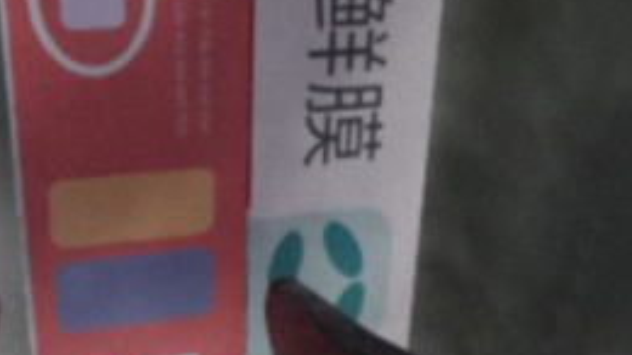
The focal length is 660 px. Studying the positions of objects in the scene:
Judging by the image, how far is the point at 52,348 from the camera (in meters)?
0.148

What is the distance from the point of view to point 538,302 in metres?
0.205

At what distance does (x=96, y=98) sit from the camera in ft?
0.449

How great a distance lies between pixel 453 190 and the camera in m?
0.224

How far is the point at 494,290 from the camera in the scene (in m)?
0.216

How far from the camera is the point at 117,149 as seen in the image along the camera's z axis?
0.466ft

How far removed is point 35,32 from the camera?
0.127 metres

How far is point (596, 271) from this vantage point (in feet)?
0.626

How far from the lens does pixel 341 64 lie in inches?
6.35
